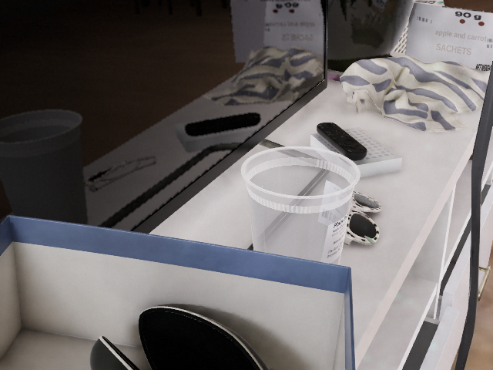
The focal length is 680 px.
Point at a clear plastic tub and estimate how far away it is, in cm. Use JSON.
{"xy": [311, 230], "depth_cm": 63.8}
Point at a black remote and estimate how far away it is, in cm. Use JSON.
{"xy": [347, 142], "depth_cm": 98.0}
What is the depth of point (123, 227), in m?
0.709
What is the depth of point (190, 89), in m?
0.786
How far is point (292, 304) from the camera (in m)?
0.520
